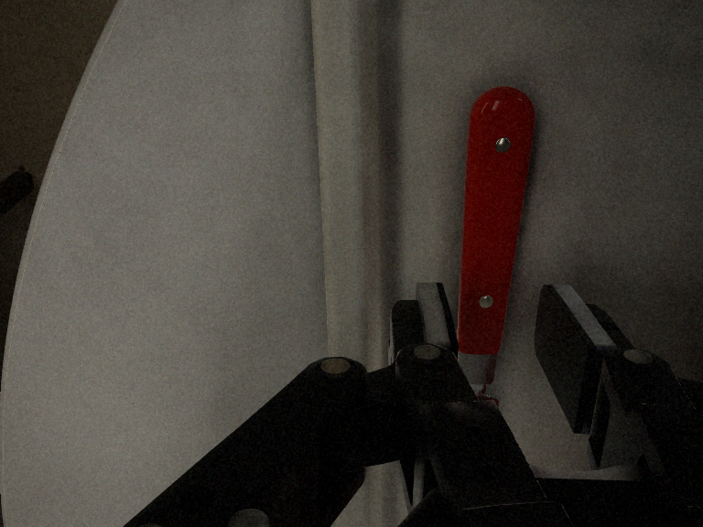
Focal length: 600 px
What's the depth of the red handled knife located at column 483, row 289 in this frame?
19.4 cm from the camera.
what's the real distance the red handled knife located at column 483, row 289 to the spot at pixel column 424, row 92
Around 6.5 cm, point to point.
distance camera the spot at pixel column 516, row 196
It's about 18.3 cm away.
Give me the depth of the spot at pixel column 195, row 489.
I'd estimate 8.8 cm.
Camera-wise, the spot at pixel column 10, row 467 or the spot at pixel column 404, row 265, which is closer?
the spot at pixel column 404, row 265
